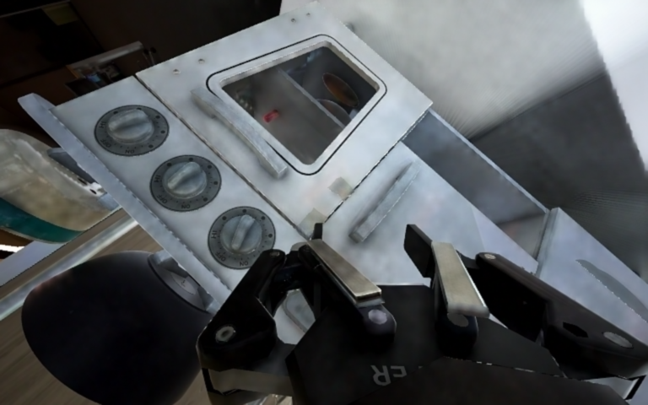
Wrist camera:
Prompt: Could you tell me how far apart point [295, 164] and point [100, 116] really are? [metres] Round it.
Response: 0.19 m

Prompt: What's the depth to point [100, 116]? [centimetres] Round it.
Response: 20 cm

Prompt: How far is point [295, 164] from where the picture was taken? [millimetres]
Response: 230 mm

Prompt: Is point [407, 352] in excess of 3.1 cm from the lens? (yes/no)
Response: yes

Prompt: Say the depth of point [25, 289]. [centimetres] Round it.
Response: 32 cm

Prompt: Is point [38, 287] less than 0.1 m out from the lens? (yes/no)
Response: no

